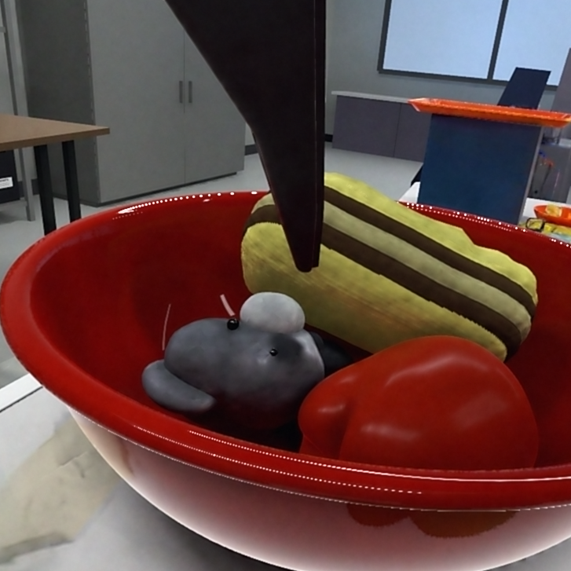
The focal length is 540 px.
Q: Distance from camera to the small grey plush animal located at (280, 370): does it exceed 28 centimetres?
A: No
Q: If I'm looking through this camera, how far away is the orange tray located at (563, 121)? A rough figure will do.
A: 120 centimetres.
Q: Depth estimate for the surface at (49, 236), please. A rough figure will do.
A: The surface at (49, 236) sits about 14 centimetres away.
Q: Could you estimate how far the surface at (455, 351) is from the camera? A rough figure will do.
A: About 12 centimetres from the camera.
Q: The surface at (404, 303) further away than the surface at (517, 169)?
A: No
